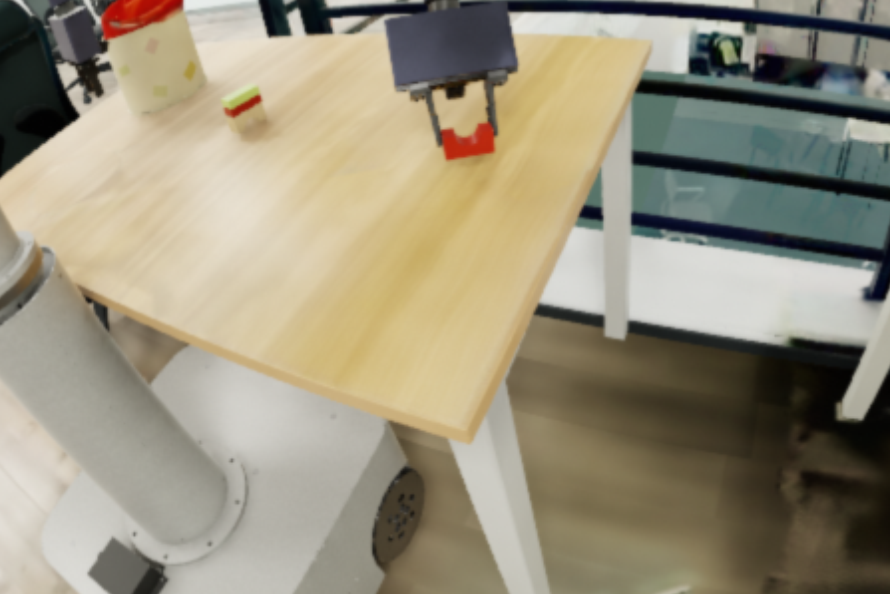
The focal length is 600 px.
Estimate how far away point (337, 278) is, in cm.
59.5
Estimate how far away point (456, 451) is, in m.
0.570
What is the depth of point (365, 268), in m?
0.603
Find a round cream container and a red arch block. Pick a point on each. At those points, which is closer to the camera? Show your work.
Round cream container: pixel (146, 34), depth ≈ 96.5 cm
Red arch block: pixel (484, 130), depth ≈ 69.6 cm
Comparison: 69.6 < 96.5
Closer to the camera: red arch block
